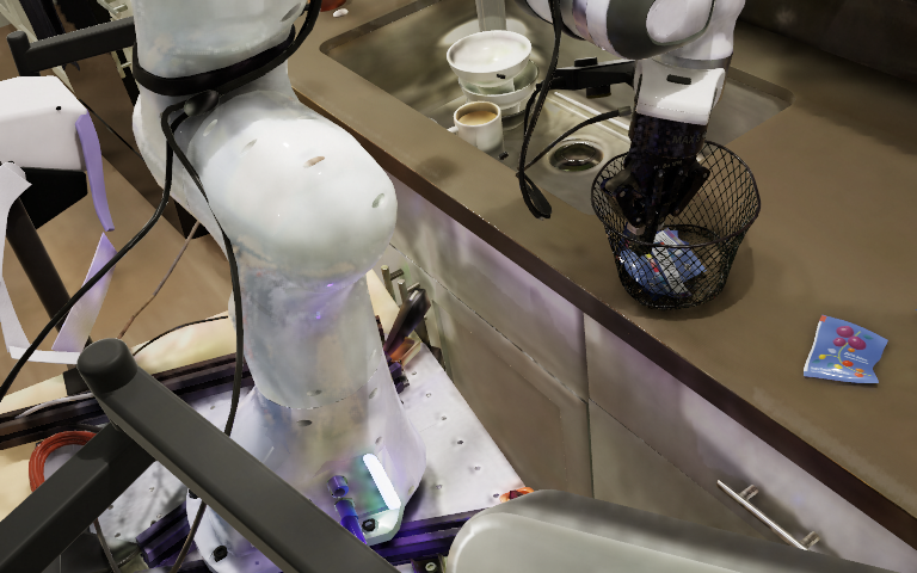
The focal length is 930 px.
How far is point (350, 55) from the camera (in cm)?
166.9
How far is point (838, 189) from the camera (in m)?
1.130
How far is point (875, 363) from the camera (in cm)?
91.9
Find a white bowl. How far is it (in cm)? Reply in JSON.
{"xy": [479, 48], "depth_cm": 172.8}
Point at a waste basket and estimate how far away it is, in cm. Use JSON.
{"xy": [757, 210], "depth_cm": 94.8}
